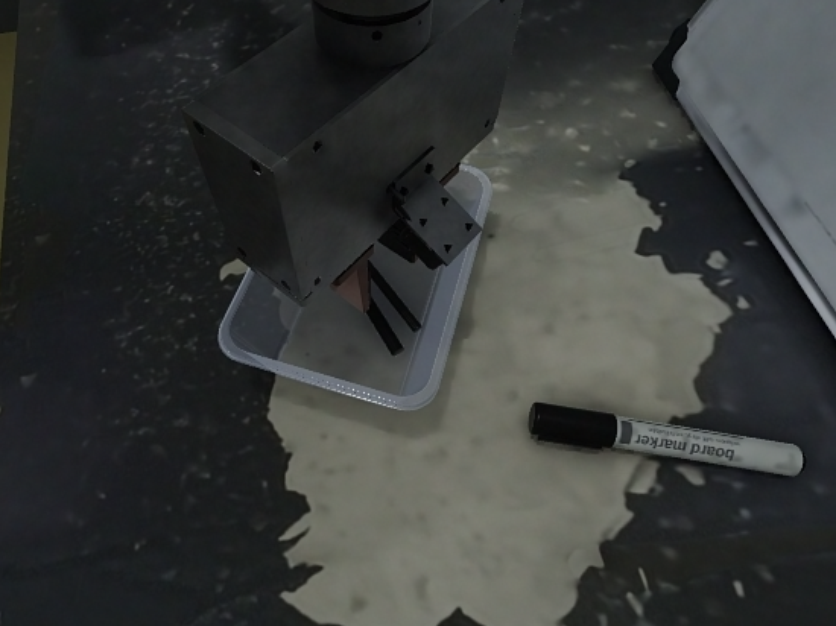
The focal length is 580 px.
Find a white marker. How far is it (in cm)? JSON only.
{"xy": [628, 435], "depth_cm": 31.6}
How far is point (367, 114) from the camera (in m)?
0.20
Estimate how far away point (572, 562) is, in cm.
30.1
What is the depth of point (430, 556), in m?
0.30
